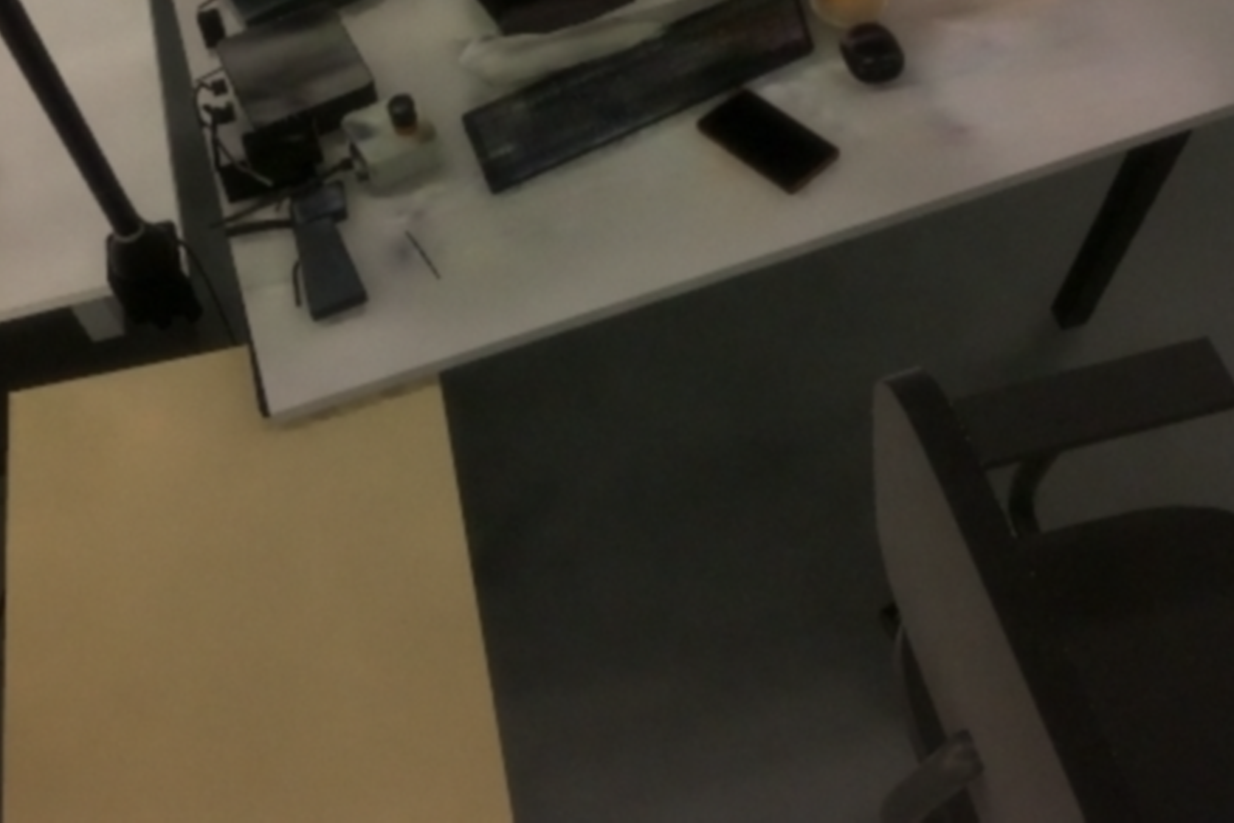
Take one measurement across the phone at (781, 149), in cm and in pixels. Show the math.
Actual size ≈ 13.4 cm
Edge pixels: (717, 107), (818, 174)
Size in pixels = sqrt((818 - 717)^2 + (174 - 107)^2) = 121 px
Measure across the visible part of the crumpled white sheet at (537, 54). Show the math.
Actual size ≈ 20.9 cm
Edge pixels: (459, 64), (641, 42)
Size in pixels = sqrt((641 - 459)^2 + (64 - 42)^2) = 183 px
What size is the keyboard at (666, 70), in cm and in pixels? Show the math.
Actual size ≈ 41.0 cm
Edge pixels: (476, 155), (802, 10)
Size in pixels = sqrt((802 - 476)^2 + (155 - 10)^2) = 357 px
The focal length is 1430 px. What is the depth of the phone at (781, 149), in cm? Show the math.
Depth = focal length * actual size / size in pixels = 1430 * 13.4 / 121 = 158.4 cm
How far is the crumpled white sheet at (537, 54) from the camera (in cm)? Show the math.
Depth = focal length * actual size / size in pixels = 1430 * 20.9 / 183 = 163.3 cm
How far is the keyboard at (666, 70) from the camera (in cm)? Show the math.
Depth = focal length * actual size / size in pixels = 1430 * 41.0 / 357 = 164.2 cm
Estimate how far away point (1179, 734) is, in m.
1.426
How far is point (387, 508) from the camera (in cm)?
140.0
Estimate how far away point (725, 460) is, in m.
2.136
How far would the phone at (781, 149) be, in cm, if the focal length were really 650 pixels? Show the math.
Depth = focal length * actual size / size in pixels = 650 * 13.4 / 121 = 72.0 cm
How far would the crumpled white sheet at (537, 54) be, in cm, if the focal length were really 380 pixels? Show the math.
Depth = focal length * actual size / size in pixels = 380 * 20.9 / 183 = 43.4 cm
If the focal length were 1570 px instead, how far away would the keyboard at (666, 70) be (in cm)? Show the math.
Depth = focal length * actual size / size in pixels = 1570 * 41.0 / 357 = 180.3 cm
